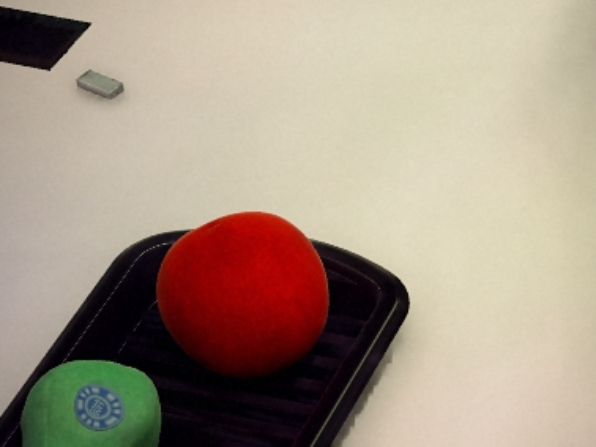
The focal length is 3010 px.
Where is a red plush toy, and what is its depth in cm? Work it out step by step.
Pixel: (221, 299)
Endpoints: (170, 334), (319, 259)
Size in pixels = √((319 - 170)² + (334 - 259)²) = 167 px
Real size ≈ 7.9 cm
Depth = focal length · real size / size in pixels = 3010 · 7.9 / 167 = 142.4 cm
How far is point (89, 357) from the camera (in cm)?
144.1
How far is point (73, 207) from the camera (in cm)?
157.3
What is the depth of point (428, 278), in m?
1.505
